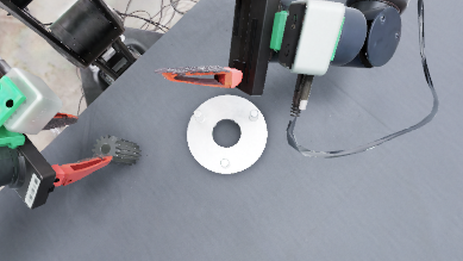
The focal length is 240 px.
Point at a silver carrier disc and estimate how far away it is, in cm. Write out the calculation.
Location: (236, 159)
Opposite edges: (187, 134), (266, 134)
Size in pixels = 266 − 187 = 79 px
Real size ≈ 13.6 cm
Distance from the camera = focal length × real size ÷ size in pixels = 240 × 13.6 ÷ 79 = 41.3 cm
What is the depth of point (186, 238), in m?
0.39
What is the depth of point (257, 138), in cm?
39.6
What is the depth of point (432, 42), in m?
0.41
